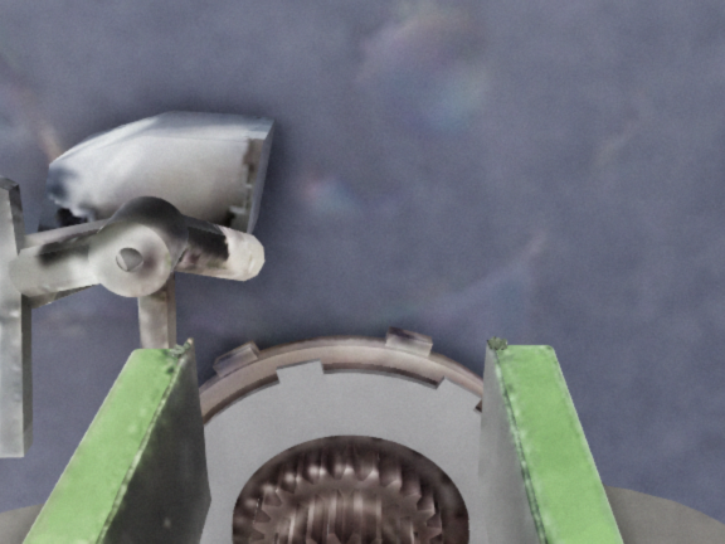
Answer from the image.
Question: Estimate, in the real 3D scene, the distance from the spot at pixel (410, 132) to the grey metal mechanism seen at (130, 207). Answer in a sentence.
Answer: The real-world distance between the spot at pixel (410, 132) and the grey metal mechanism seen at (130, 207) is approximately 7.6 cm.

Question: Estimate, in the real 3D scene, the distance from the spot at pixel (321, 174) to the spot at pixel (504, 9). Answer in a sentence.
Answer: The real-world distance between the spot at pixel (321, 174) and the spot at pixel (504, 9) is approximately 5.3 cm.

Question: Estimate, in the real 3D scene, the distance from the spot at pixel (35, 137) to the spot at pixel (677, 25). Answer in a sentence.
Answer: The real-world distance between the spot at pixel (35, 137) and the spot at pixel (677, 25) is approximately 14.3 cm.

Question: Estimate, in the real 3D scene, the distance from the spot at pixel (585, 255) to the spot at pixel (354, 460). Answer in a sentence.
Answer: The real-world distance between the spot at pixel (585, 255) and the spot at pixel (354, 460) is approximately 7.7 cm.

